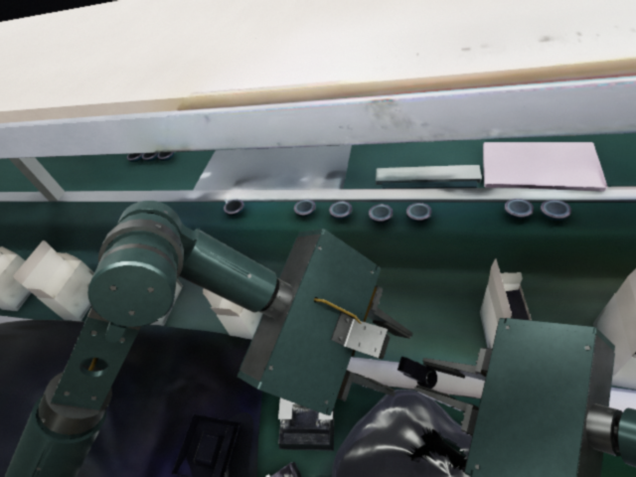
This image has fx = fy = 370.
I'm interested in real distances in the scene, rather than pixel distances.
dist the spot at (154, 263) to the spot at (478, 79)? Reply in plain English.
The distance of the spot at (154, 263) from the spot at (478, 79) is about 0.268 m.

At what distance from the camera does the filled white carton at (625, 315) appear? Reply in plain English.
In this image, the depth of the filled white carton at (625, 315) is roughly 0.544 m.

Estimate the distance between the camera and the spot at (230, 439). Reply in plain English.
The z-distance from the camera to the spot at (230, 439) is 0.584 m.

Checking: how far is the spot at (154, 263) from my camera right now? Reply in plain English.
In camera coordinates, the spot at (154, 263) has a depth of 0.208 m.

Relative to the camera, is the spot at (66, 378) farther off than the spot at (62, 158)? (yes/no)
no

